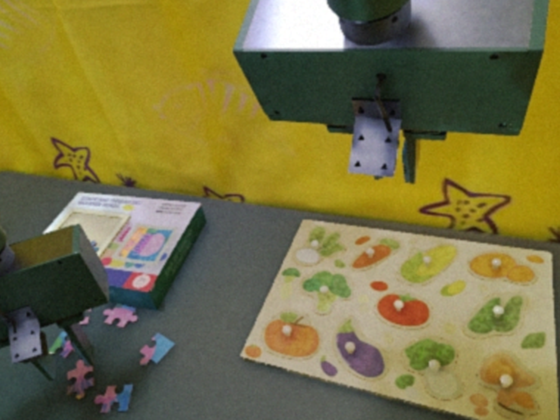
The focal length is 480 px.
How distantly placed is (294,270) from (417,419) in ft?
0.717

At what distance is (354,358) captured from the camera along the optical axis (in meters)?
0.501

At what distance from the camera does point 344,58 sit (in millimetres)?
255

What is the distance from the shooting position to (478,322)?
51.5 centimetres

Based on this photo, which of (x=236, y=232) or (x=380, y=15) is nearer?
(x=380, y=15)

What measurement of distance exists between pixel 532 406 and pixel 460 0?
368 millimetres

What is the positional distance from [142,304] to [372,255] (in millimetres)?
291

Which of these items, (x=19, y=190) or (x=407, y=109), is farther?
(x=19, y=190)

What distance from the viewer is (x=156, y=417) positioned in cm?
48.7

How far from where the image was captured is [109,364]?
543mm

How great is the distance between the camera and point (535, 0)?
0.758 feet

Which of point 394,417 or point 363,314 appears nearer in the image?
point 394,417

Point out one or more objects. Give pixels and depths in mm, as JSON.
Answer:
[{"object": "wooden vegetable puzzle board", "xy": [451, 294], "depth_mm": 546}]

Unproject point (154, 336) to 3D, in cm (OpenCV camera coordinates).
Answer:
(-14.9, 15.0, 56.0)

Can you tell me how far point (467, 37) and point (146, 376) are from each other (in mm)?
459

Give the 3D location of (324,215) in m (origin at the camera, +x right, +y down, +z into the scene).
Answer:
(0.062, 0.008, 0.682)

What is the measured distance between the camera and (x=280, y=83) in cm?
29.0

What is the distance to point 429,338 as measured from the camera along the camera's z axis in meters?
0.508
